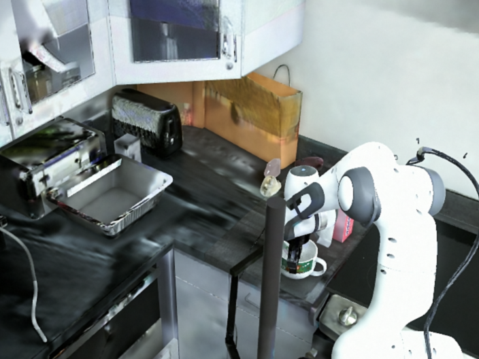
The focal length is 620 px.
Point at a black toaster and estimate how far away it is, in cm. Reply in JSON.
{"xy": [154, 141], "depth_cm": 228.8}
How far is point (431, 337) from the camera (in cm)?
119.6
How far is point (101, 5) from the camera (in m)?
1.65
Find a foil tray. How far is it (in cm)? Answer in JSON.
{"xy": [101, 190], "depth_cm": 213.0}
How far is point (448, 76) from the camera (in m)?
1.96
